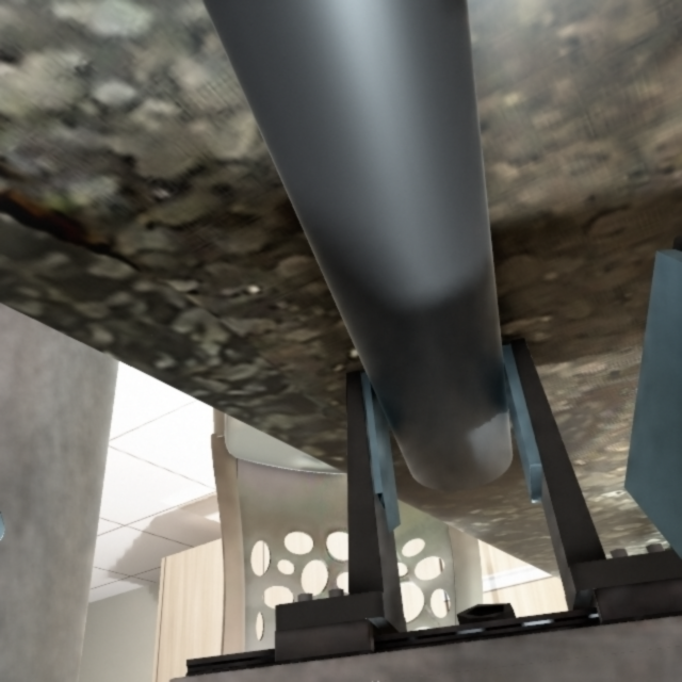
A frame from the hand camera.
1. How far does the camera sit from the black remote back cover near 401,165?
Around 11.8 cm.
2. Quick one: depth of point 13,483?
Around 25.3 cm.
3. point 404,329 vs point 297,518, which is further away
Point 297,518.
4. Is point 343,454 or point 262,388 the nearer one?
Point 262,388.
5. From where the camera stands, is point 408,478 or point 83,118 closer?
Point 83,118.
6. Can you measure point 297,518 to the black remote back cover near 401,165?
Around 92.8 cm.
